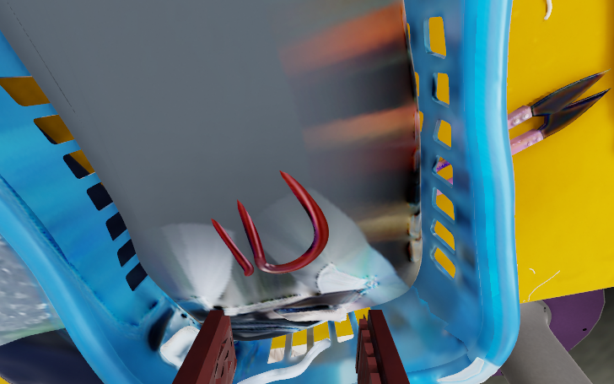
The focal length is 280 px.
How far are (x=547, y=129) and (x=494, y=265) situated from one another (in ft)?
0.381

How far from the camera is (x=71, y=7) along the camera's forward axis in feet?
0.357

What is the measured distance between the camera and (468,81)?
9.2 centimetres

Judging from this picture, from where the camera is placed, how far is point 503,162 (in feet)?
0.321

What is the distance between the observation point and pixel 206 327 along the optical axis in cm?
7.5

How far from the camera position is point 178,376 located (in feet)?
0.205

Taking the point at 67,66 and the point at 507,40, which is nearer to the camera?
the point at 507,40

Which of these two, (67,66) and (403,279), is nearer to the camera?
(67,66)

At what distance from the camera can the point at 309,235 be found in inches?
6.05

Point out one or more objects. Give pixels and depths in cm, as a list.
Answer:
- red handled scissors (320, 229): 14.8 cm
- white cable (297, 370): 14.8 cm
- dark grey rectangular panel (209, 140): 12.9 cm
- small pink thread snips (562, 108): 16.2 cm

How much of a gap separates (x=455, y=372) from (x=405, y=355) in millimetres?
27

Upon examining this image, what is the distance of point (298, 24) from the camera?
10.9cm

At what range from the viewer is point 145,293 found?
0.168 meters

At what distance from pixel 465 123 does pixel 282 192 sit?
84 millimetres

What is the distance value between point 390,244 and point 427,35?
10.2 centimetres

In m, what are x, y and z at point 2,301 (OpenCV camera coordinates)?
(-0.161, 0.058, 0.150)

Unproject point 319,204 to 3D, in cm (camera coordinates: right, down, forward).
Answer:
(0.7, 0.7, 14.4)

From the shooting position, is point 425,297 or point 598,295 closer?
point 425,297
